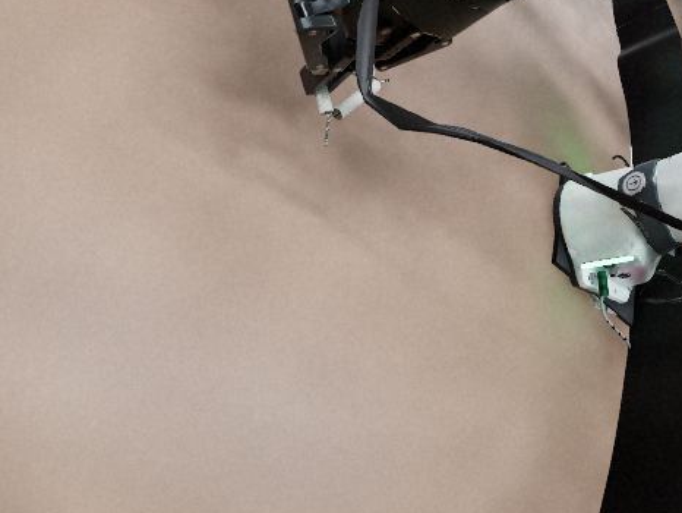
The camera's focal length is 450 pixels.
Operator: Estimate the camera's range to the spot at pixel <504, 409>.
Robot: about 0.458 meters
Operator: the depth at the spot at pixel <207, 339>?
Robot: about 0.315 meters
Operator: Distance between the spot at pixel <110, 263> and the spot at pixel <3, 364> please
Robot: about 0.105 meters
